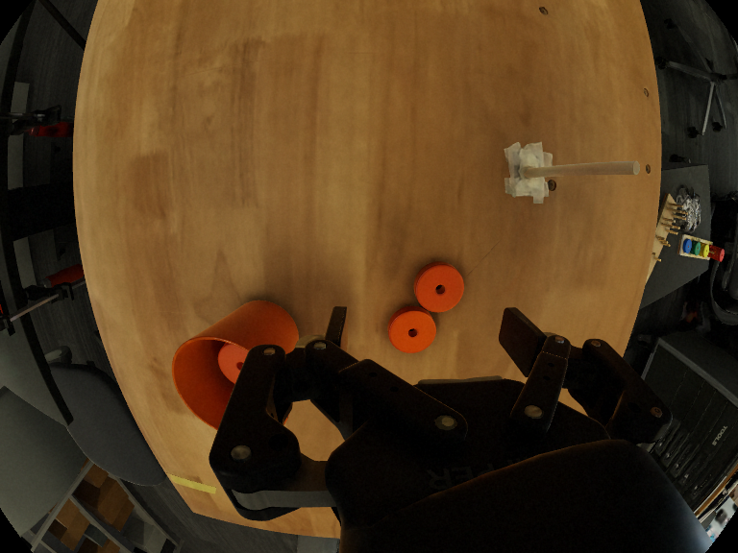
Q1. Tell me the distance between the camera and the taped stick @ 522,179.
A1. 196 mm

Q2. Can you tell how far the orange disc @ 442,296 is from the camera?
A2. 214 mm

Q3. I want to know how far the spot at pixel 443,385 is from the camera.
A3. 90 mm

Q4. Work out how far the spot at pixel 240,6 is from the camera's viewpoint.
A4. 153 mm

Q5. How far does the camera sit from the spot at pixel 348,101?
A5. 182 mm

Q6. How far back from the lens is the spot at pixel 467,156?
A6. 194 mm

